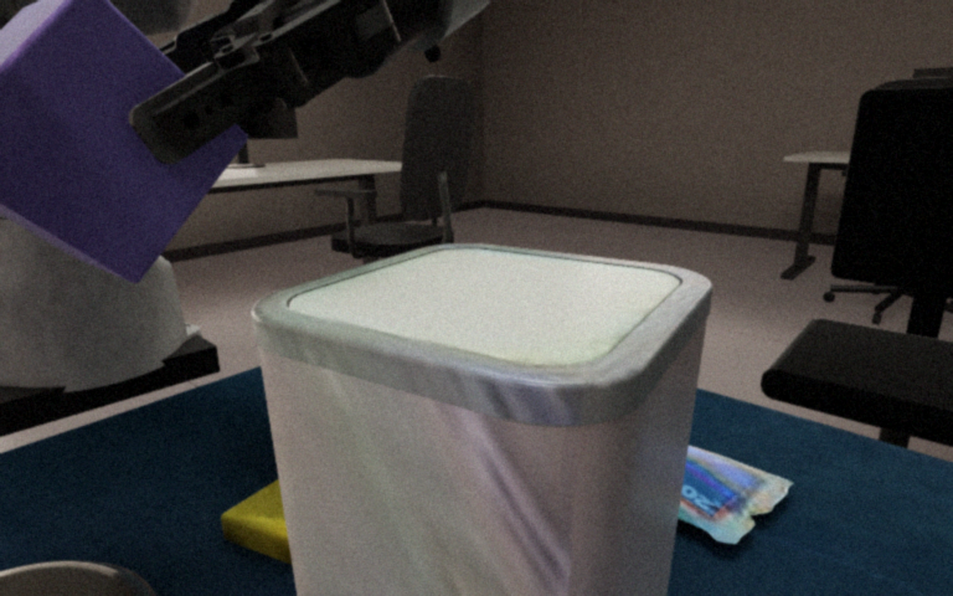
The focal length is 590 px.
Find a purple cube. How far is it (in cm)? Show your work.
Location: (82, 85)
Opposite edges: (18, 224), (154, 44)
Size in the image = sqrt((154 - 18)^2 + (224 - 44)^2) = 226 px
True size ≈ 7.7 cm
Depth = focal length * true size / size in the image = 590 * 7.7 / 226 = 20.1 cm
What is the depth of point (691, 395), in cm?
22.6
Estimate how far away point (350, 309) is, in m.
0.196
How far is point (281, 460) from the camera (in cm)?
20.6
